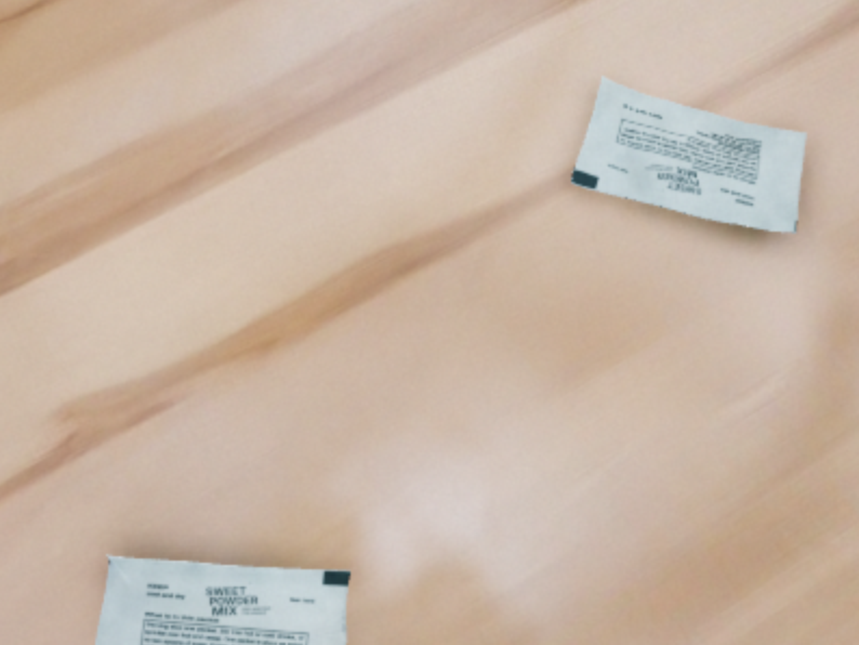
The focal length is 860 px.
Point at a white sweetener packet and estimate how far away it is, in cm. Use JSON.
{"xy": [150, 615], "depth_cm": 20.8}
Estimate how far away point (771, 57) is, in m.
0.253
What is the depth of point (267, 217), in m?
0.235
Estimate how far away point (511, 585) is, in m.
0.215
